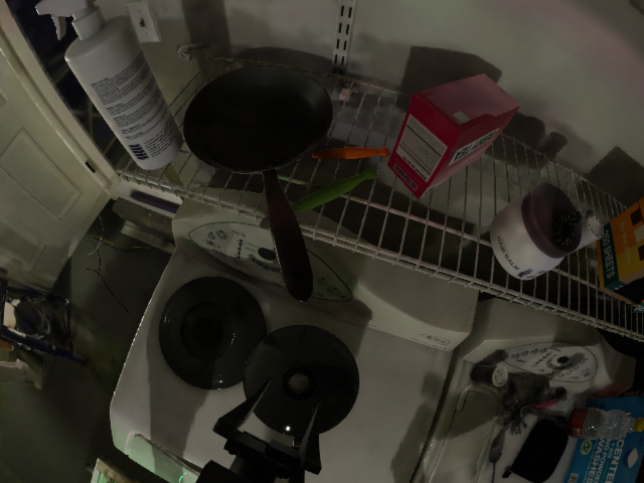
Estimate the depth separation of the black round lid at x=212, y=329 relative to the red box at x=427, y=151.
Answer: Approximately 24.5 cm
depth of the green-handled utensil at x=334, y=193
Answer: Approximately 35.0 cm
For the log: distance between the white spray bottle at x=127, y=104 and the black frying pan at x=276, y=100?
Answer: Approximately 22.9 cm
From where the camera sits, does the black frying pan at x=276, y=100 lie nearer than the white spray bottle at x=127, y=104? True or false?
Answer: False
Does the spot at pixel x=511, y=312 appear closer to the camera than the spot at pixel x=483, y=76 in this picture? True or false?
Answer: False
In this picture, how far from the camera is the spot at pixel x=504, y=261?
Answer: Approximately 32.2 cm
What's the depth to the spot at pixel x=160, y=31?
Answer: Approximately 45.7 cm
